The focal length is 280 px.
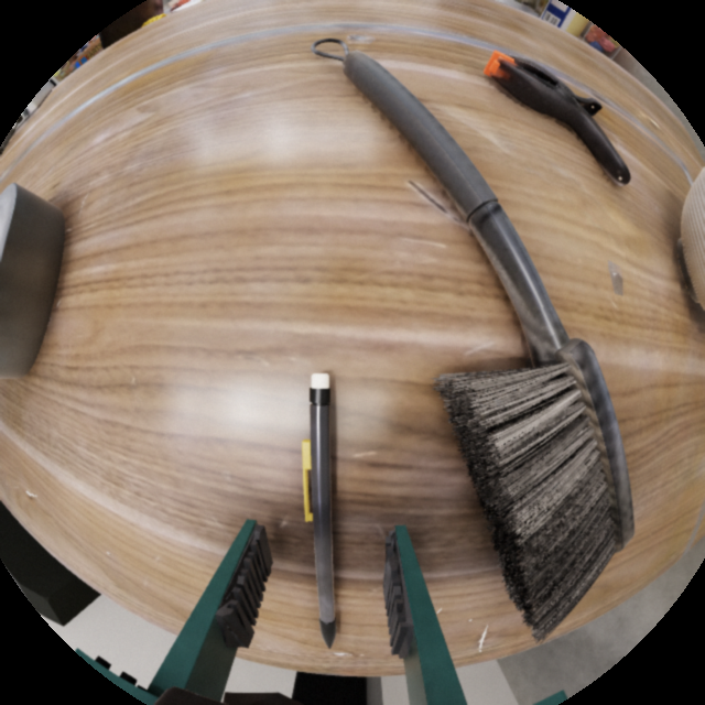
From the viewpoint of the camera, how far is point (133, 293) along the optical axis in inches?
4.12

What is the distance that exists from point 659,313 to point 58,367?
37.8 cm

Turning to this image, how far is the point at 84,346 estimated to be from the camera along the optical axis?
0.341 feet

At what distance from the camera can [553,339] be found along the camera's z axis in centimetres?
8.1

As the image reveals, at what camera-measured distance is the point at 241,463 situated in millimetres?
101

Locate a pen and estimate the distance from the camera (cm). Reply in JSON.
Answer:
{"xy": [324, 556], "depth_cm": 9.1}

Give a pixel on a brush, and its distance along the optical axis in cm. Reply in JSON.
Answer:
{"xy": [563, 473], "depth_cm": 6.7}

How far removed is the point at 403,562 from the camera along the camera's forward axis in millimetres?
70

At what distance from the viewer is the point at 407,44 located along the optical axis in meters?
0.11

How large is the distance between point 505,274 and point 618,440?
78mm

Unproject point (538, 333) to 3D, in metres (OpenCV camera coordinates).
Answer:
(0.066, -0.007, 0.085)

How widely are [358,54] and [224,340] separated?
6.38 inches

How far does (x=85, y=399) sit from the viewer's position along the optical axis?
4.04 inches

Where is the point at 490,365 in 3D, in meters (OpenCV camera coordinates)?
(0.054, 0.005, 0.102)

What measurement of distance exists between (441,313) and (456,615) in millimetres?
156

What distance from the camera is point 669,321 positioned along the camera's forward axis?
0.333ft
